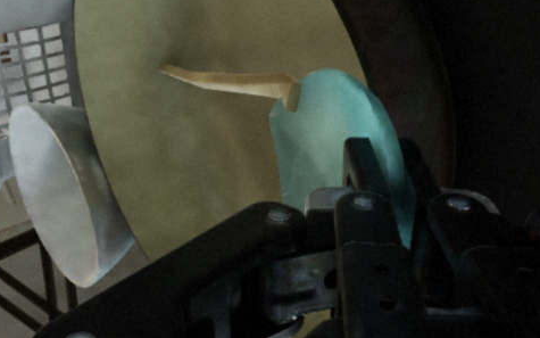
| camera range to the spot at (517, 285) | 9 centimetres |
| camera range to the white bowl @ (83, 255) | 53 centimetres |
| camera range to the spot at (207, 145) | 44 centimetres |
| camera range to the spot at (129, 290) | 10 centimetres |
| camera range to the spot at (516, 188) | 27 centimetres |
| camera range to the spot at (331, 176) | 21 centimetres |
